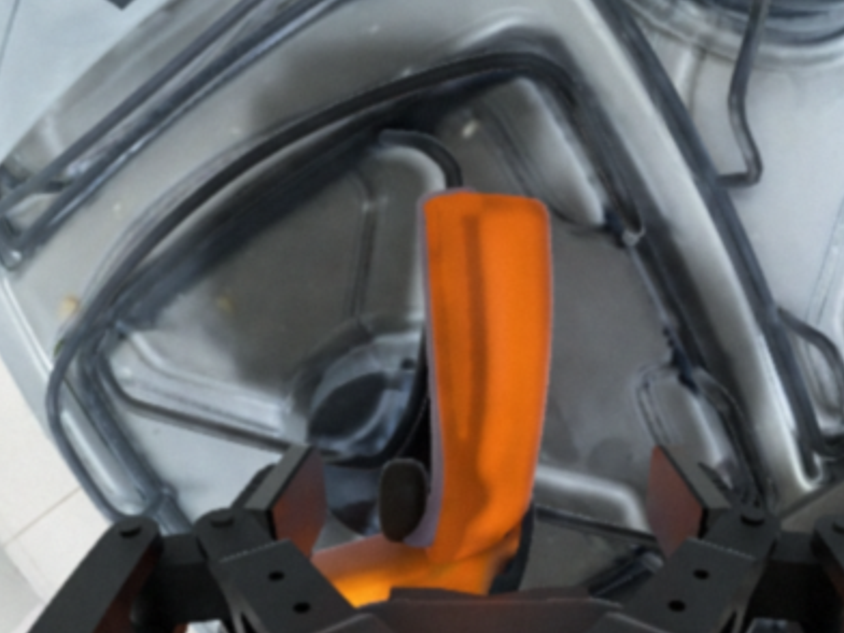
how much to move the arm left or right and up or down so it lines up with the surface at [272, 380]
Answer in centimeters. Left: 8cm; up: 1cm
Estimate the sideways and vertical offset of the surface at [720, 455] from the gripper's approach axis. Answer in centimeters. Right: 10cm; down: 3cm
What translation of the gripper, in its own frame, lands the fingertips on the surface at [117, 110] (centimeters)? Left: 12cm; up: 11cm; forward: 3cm
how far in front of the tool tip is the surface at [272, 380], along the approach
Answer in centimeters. Approx. 7cm
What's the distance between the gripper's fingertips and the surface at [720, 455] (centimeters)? Approx. 13cm
